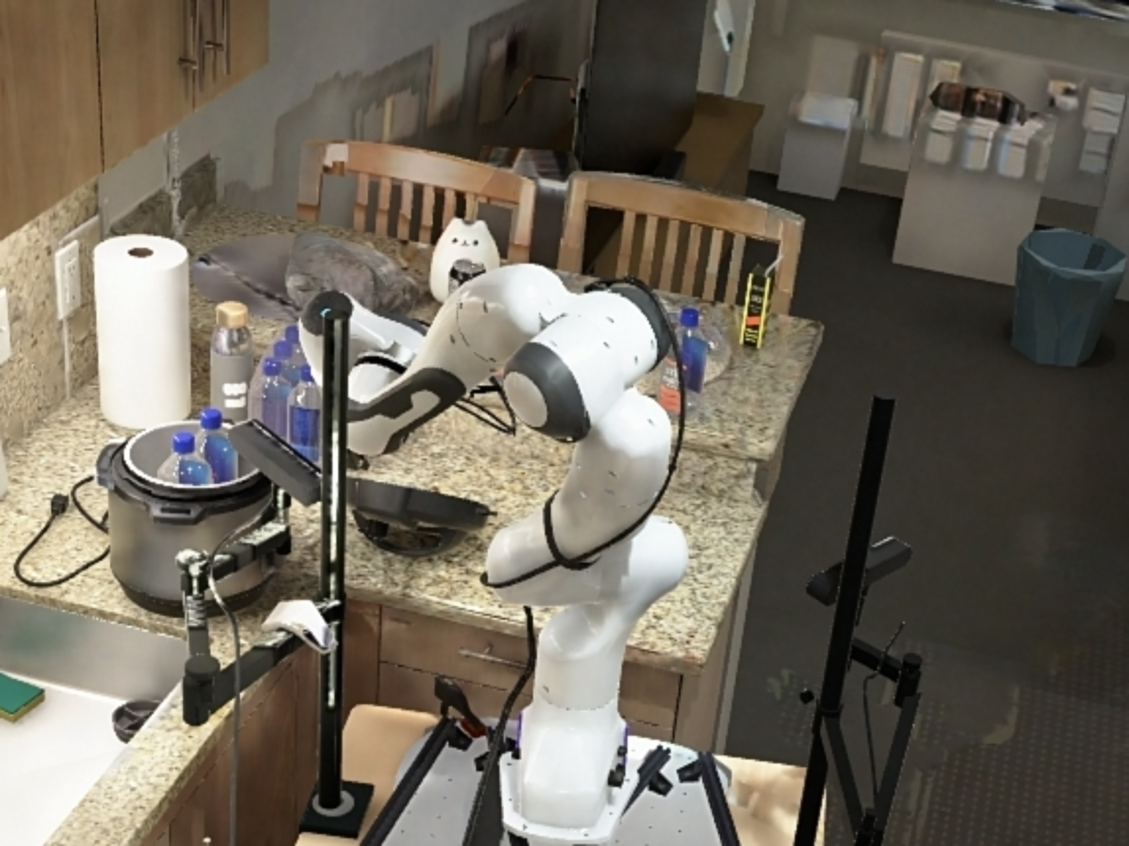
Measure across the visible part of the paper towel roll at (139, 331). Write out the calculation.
Real size ≈ 14.3 cm
Edge pixels: (96, 332), (188, 330)
Size in the image = √((188 − 96)² + (332 − 330)²) = 92 px
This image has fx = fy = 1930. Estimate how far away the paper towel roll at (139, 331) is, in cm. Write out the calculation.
Distance = focal length × real size / size in the image = 1930 × 14.3 / 92 = 300.0 cm
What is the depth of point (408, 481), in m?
3.13
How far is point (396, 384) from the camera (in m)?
2.35
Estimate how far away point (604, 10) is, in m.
4.41
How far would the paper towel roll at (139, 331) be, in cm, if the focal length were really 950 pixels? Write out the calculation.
Distance = focal length × real size / size in the image = 950 × 14.3 / 92 = 147.7 cm
